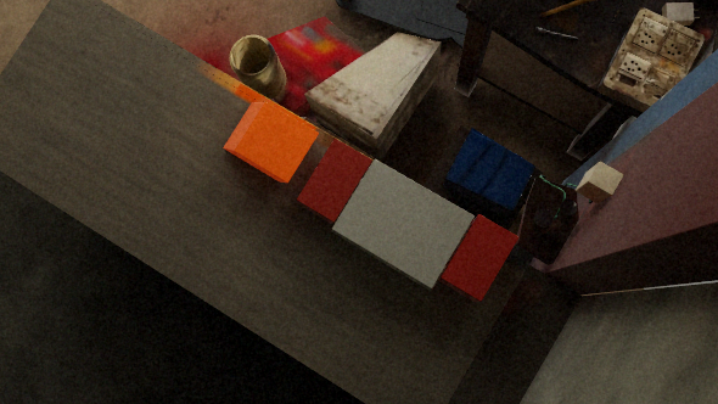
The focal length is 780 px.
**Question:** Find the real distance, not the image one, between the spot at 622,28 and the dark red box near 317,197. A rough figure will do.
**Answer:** 0.8m.

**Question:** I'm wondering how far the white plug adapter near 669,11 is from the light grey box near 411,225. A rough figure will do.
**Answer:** 0.8m.

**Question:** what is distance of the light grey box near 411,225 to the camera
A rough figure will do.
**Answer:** 1.6m.

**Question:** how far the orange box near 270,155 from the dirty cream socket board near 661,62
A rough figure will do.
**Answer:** 0.9m.

